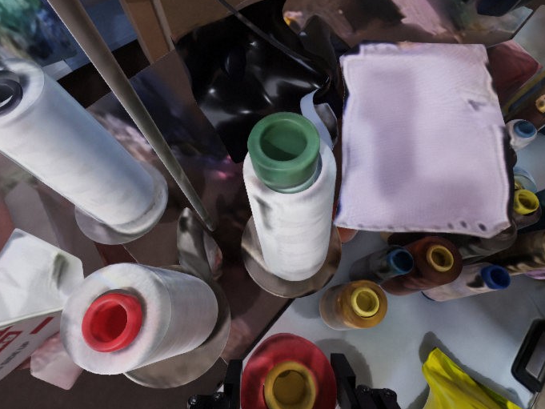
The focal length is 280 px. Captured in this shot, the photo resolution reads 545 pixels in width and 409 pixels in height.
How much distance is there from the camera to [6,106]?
0.525ft

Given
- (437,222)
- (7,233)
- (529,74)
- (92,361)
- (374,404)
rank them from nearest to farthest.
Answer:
(374,404) < (92,361) < (437,222) < (529,74) < (7,233)

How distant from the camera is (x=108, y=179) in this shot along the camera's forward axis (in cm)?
23.8

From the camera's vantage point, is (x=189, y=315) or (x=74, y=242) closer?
(x=189, y=315)

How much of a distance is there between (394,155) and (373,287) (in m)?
0.13

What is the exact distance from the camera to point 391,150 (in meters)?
0.28

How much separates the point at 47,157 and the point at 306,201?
0.18m

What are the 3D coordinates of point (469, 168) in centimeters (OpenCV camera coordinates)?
(17.9, -3.3, 25.9)

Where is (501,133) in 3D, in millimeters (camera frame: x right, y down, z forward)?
(202, -63, 253)

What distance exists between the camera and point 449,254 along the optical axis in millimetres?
268

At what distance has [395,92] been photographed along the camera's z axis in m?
0.29

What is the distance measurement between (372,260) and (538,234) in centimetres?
15.7

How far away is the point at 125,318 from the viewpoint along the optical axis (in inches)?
7.46

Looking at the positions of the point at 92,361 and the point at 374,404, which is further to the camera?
the point at 92,361

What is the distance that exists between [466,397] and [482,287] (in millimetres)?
114

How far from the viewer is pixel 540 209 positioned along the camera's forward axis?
0.967ft

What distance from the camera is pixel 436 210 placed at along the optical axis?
0.853 ft
